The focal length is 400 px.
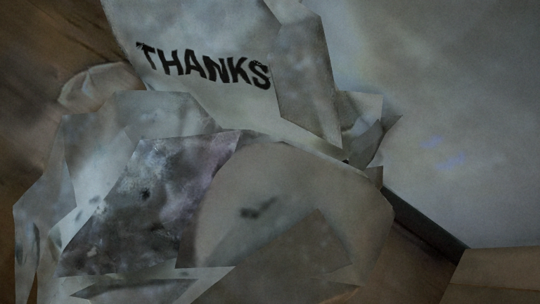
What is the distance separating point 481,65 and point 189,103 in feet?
0.90

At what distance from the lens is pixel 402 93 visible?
429mm

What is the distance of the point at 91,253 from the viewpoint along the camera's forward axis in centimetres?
32.7

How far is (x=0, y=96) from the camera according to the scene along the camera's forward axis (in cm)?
69.0

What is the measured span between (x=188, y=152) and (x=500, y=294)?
0.43 meters

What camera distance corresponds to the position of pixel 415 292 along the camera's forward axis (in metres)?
0.72

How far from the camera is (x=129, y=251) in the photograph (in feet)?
1.08

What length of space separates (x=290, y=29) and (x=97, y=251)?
254 millimetres

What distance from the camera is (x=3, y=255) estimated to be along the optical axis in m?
0.63

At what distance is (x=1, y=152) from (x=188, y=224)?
54.0cm

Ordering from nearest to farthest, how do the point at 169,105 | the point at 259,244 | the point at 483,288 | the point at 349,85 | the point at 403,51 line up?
the point at 259,244
the point at 403,51
the point at 169,105
the point at 349,85
the point at 483,288

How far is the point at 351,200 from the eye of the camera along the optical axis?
304 mm

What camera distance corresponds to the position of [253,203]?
0.30 metres

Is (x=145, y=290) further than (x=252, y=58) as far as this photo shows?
No

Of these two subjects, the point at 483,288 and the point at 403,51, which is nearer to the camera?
the point at 403,51

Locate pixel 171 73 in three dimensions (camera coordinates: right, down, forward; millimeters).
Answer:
(-116, -92, 463)

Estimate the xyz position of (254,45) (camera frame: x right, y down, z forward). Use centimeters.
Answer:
(-1.6, -11.1, 41.3)

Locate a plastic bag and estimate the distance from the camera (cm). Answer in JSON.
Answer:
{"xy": [262, 222], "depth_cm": 30.1}
